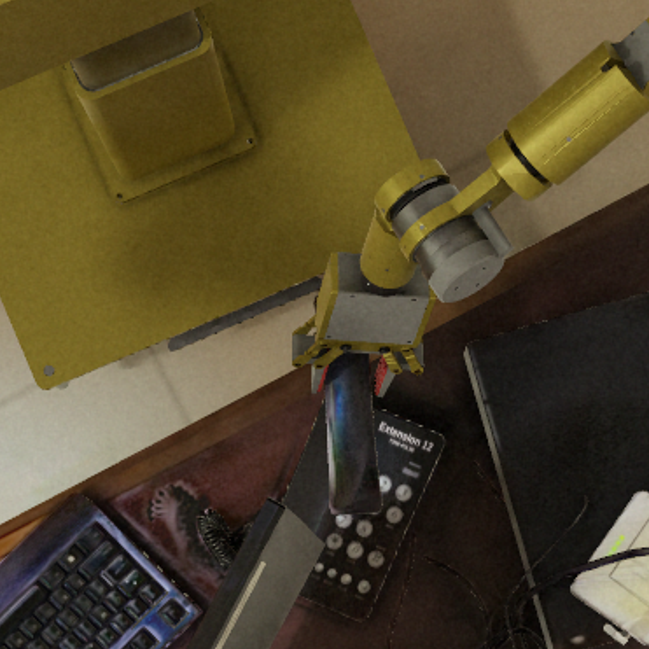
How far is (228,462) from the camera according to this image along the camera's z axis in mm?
2975

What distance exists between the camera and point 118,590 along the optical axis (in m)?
2.939

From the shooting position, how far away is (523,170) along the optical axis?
2.425 m

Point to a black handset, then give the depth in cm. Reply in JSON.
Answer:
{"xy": [347, 371], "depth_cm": 279.3}

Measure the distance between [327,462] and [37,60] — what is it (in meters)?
0.519

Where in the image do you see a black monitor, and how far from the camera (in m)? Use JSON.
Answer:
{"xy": [280, 565], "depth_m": 2.654}

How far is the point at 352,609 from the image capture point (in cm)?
293.5

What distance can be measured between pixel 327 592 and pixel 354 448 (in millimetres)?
202

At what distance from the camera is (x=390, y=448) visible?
2927mm

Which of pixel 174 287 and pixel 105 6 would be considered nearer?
pixel 105 6

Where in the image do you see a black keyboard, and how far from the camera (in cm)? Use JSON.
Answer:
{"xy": [56, 621], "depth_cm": 294.1}

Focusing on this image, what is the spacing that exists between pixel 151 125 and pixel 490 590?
2.050 feet

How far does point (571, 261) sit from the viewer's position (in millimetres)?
2991

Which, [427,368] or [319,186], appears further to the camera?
[319,186]

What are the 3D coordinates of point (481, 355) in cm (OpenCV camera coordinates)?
(14.9, 3.0, 288.4)

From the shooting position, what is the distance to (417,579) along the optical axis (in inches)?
116.53

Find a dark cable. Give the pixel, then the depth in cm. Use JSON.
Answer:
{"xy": [634, 551], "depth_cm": 273.7}

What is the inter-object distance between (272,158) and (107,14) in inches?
34.84

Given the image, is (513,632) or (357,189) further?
(357,189)

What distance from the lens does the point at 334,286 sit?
2.612 m

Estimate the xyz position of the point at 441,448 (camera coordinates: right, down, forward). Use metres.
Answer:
(0.113, 0.119, 2.926)
